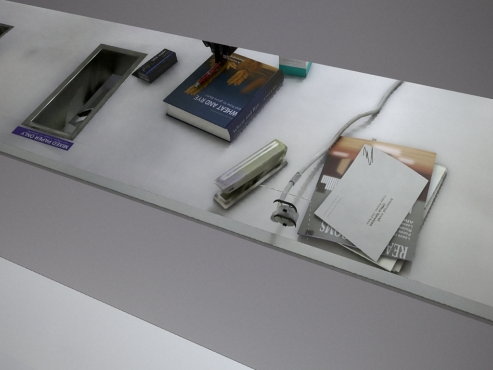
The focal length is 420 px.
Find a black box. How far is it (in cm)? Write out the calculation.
Pixel: (168, 59)
Edges: (140, 79), (174, 52)
Span in the image = √((174 - 140)² + (79 - 52)²) = 43 px
Real span ≈ 11.8 cm
Depth = focal length · real span / span in the image = 420 · 11.8 / 43 = 115.3 cm
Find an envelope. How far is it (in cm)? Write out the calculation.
Pixel: (370, 228)
Edges: (342, 177), (402, 221)
Span in the image = √((402 - 342)² + (221 - 177)²) = 74 px
Real span ≈ 14.4 cm
Depth = focal length · real span / span in the image = 420 · 14.4 / 74 = 81.7 cm
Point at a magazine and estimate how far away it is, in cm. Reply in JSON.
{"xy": [338, 165], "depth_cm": 86.9}
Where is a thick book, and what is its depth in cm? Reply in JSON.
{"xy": [220, 105], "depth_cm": 97.1}
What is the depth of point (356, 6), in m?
0.308
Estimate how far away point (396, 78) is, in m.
0.342
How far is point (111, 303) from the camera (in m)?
1.629
